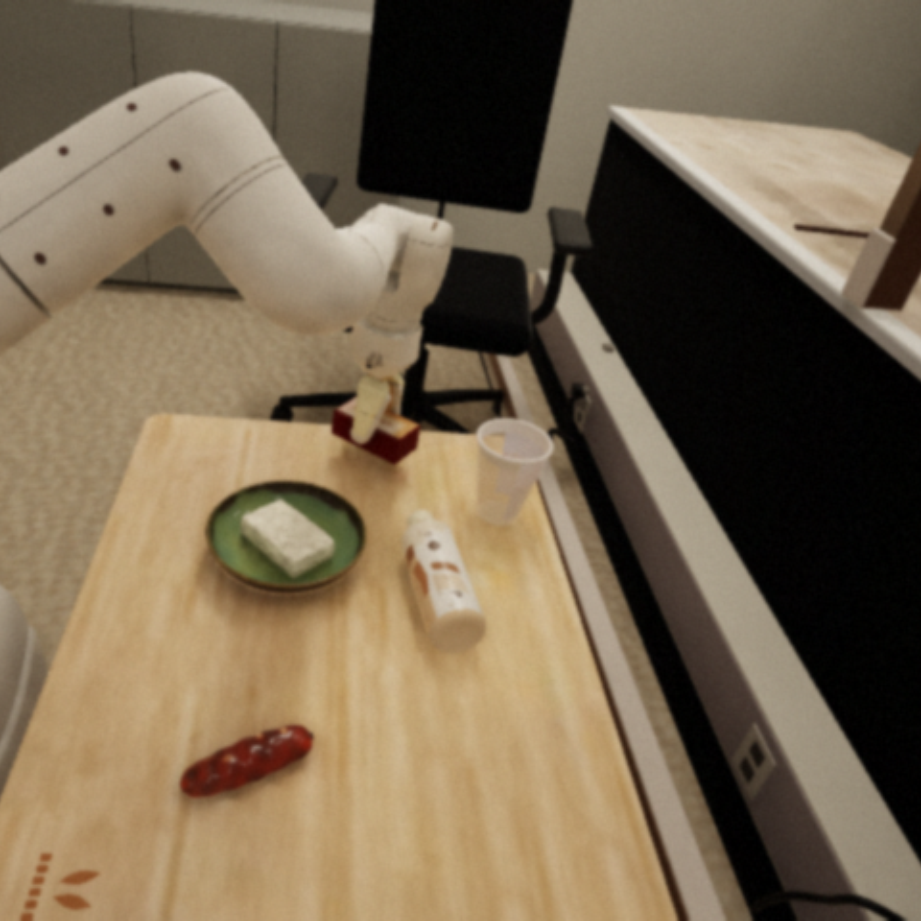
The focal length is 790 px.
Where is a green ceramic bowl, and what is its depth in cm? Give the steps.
Pixel: (313, 503)
Endpoints: (205, 537), (366, 537)
Apparent span = 366 − 205 = 161 px
Real span ≈ 20.0 cm
Depth = focal length × real span / apparent span = 790 × 20.0 / 161 = 98.1 cm
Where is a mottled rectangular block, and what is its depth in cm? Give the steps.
Pixel: (283, 530)
Endpoints: (268, 558), (304, 516)
Apparent span = √((304 − 268)² + (558 − 516)²) = 55 px
Real span ≈ 7.2 cm
Depth = focal length × real span / apparent span = 790 × 7.2 / 55 = 103.4 cm
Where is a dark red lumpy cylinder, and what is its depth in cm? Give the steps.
Pixel: (252, 758)
Endpoints: (182, 790), (310, 732)
Apparent span = √((310 − 182)² + (790 − 732)²) = 141 px
Real span ≈ 13.1 cm
Depth = focal length × real span / apparent span = 790 × 13.1 / 141 = 73.4 cm
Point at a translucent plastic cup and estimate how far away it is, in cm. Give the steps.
Pixel: (519, 469)
Endpoints: (514, 420), (514, 521)
Apparent span = 521 − 420 = 101 px
Real span ≈ 14.1 cm
Depth = focal length × real span / apparent span = 790 × 14.1 / 101 = 110.3 cm
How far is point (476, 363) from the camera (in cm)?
248.6
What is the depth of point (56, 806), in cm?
71.9
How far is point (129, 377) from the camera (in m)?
2.204
